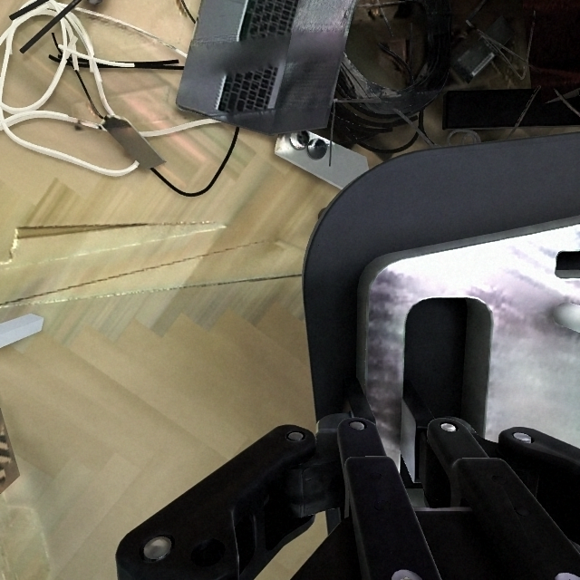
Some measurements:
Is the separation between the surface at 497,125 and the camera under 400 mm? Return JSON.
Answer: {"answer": false}
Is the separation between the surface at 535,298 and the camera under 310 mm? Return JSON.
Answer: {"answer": true}
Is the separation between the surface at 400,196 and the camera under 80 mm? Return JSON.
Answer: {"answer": false}
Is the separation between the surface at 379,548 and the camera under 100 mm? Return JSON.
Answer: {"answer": true}
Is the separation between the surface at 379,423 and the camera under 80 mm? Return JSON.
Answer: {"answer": false}
